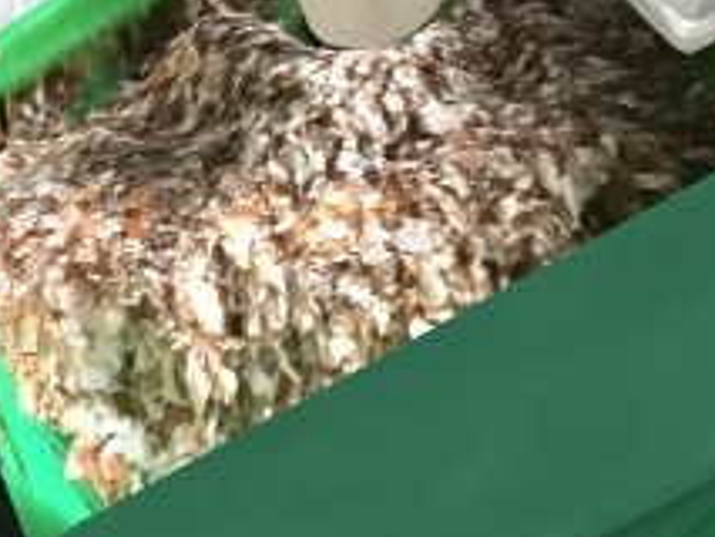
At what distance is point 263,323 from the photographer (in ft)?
1.720

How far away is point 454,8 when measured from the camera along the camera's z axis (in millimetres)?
643

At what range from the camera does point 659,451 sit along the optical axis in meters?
0.443

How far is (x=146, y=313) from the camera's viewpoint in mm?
533

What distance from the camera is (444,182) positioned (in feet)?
1.795

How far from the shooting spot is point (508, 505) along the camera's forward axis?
421 millimetres

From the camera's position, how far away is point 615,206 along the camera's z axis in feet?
1.773

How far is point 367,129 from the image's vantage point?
0.571 m

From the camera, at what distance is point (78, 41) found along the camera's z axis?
26.34 inches

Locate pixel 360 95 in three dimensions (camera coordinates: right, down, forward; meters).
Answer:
(0.001, -0.095, 0.571)
